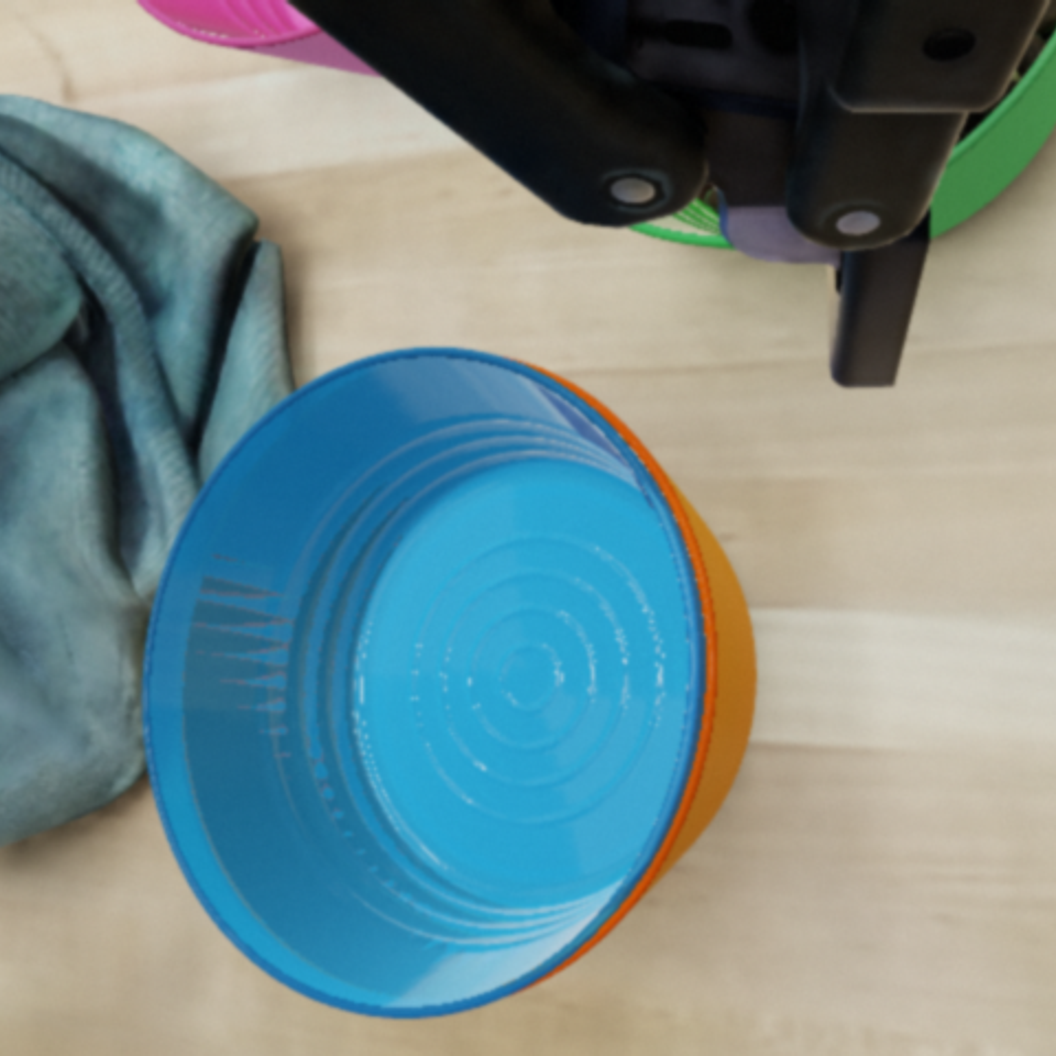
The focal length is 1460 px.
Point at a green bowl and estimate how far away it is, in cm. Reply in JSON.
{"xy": [969, 181], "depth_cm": 25.5}
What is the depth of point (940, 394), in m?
0.285
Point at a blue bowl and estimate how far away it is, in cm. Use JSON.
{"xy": [390, 779], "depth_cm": 31.3}
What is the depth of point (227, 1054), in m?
0.335
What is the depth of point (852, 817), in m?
0.282
